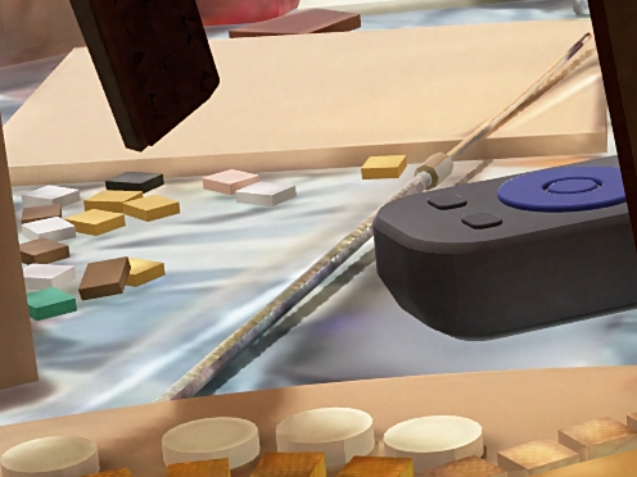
measured depth of the thin skewer @ [202, 372]: 16.4 in.
less depth (the black remote control @ [554, 246] vs the loose chip @ [211, 184]): The black remote control.
the surface at [328, 457] depth estimate: 13.9 in.
the black remote control @ [554, 246]–the loose chip @ [211, 184] distance: 5.9 in.
